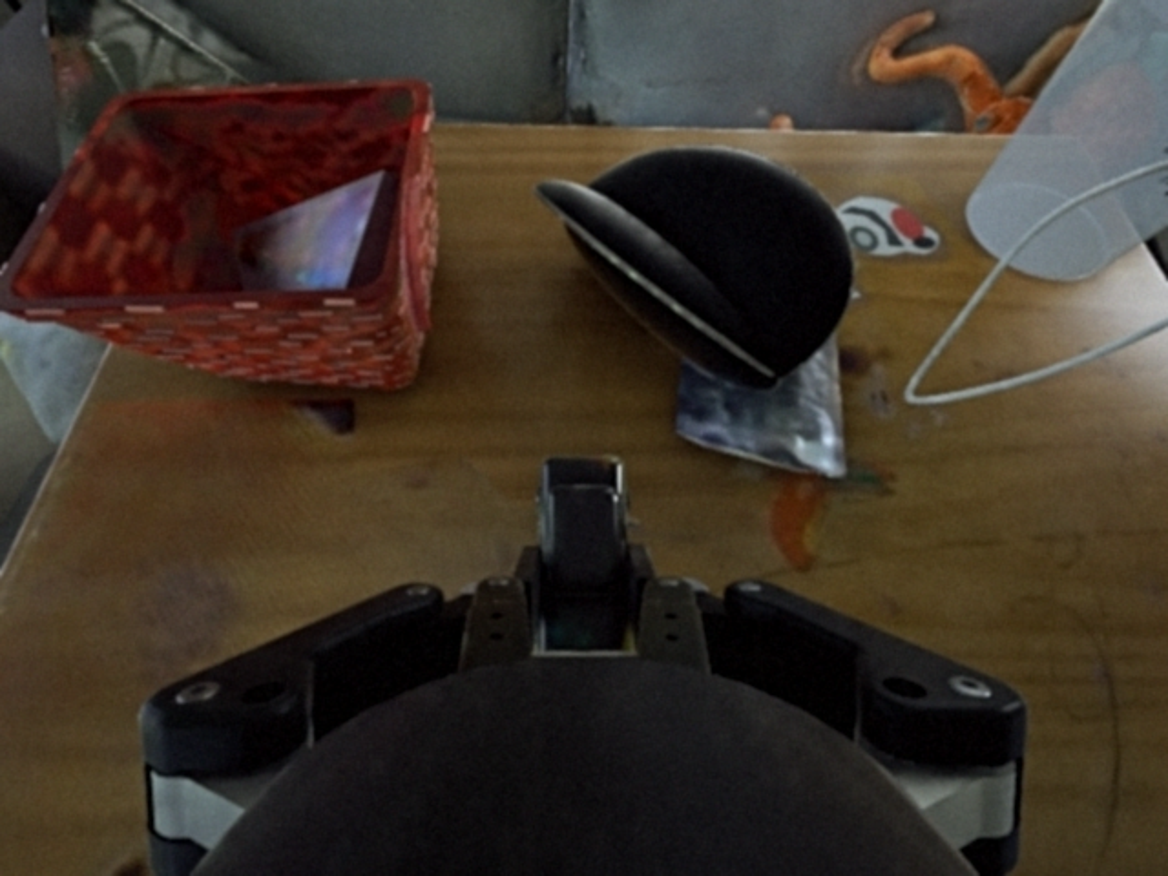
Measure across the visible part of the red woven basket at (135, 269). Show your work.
Actual size ≈ 12.4 cm
Opposite edges: (211, 372), (229, 87)
Apparent size = √((229 − 211)² + (372 − 87)²) = 286 px
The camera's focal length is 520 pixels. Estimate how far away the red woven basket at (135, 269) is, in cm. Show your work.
Depth = focal length × actual size ÷ apparent size = 520 × 12.4 ÷ 286 = 22.5 cm
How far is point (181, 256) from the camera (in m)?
0.245
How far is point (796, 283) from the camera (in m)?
0.201
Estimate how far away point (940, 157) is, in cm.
35.1
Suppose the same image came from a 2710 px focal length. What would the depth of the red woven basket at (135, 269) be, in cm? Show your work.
Depth = focal length × actual size ÷ apparent size = 2710 × 12.4 ÷ 286 = 117.5 cm
